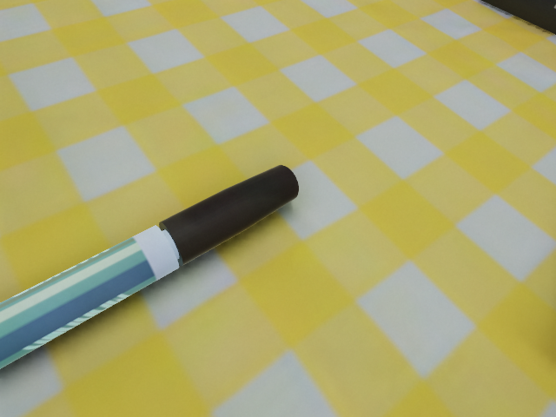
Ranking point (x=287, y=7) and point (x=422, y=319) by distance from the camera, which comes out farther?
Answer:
Point (x=287, y=7)
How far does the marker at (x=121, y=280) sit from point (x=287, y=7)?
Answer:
19.4cm
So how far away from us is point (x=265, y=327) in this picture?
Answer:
11.8cm
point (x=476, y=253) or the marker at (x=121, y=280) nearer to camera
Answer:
The marker at (x=121, y=280)
